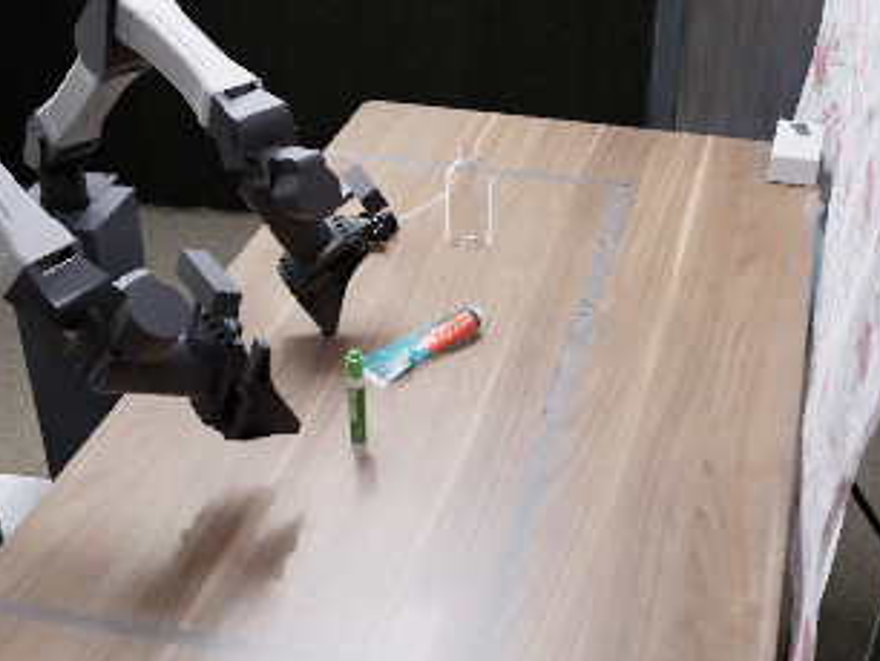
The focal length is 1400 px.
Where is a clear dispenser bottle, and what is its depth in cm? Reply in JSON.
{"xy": [467, 182], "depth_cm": 176.3}
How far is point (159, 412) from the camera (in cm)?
151.4
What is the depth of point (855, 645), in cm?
248.0
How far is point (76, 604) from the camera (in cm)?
126.1
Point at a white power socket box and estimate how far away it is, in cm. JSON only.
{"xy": [786, 159], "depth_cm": 199.2}
